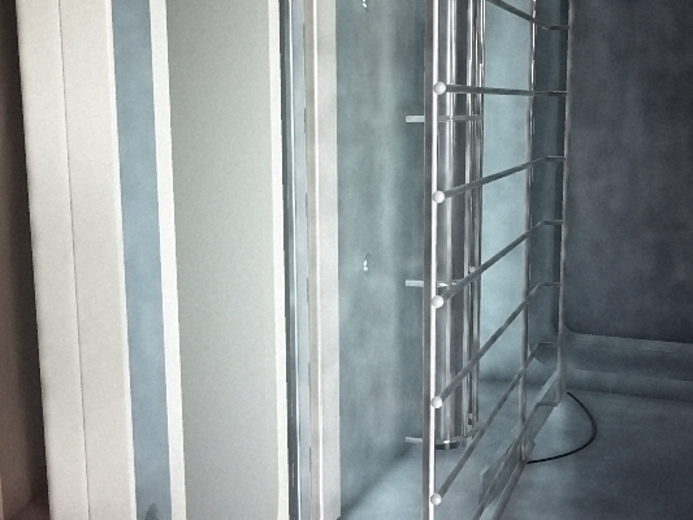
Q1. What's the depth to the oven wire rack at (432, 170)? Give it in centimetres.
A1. ~19.6 centimetres

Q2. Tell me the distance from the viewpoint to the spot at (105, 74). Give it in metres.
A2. ~0.097 metres

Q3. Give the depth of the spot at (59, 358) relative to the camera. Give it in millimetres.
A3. ~103 millimetres

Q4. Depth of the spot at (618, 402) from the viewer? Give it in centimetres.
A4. ~41.5 centimetres

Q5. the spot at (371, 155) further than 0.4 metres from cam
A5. no

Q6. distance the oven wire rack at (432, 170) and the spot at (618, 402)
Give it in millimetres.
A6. ~257 millimetres

